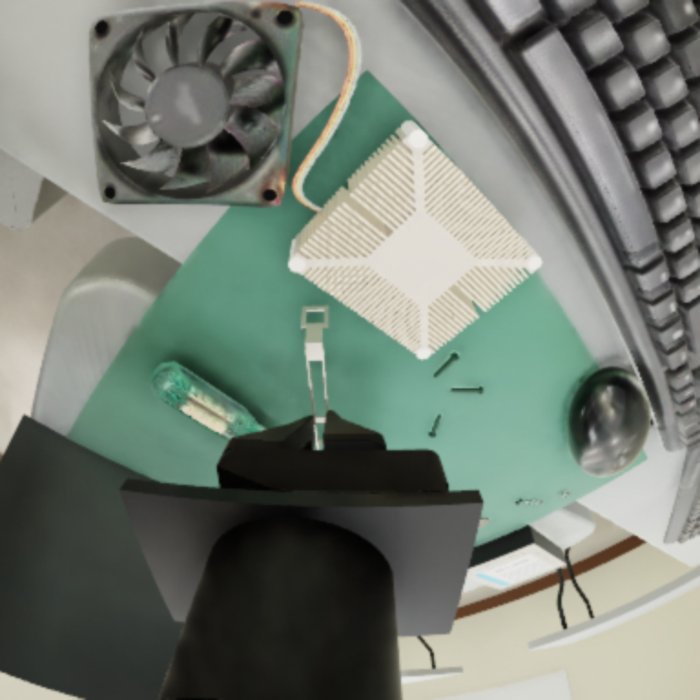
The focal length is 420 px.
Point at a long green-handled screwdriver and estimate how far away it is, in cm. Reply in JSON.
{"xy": [234, 418], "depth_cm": 22.3}
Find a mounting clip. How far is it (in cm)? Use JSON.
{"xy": [316, 343], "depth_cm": 17.2}
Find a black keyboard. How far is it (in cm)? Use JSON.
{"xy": [691, 305], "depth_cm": 17.1}
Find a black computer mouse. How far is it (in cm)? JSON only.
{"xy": [593, 434], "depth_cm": 24.6}
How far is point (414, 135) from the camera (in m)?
0.12
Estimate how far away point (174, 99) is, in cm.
11.5
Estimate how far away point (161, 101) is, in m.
0.11
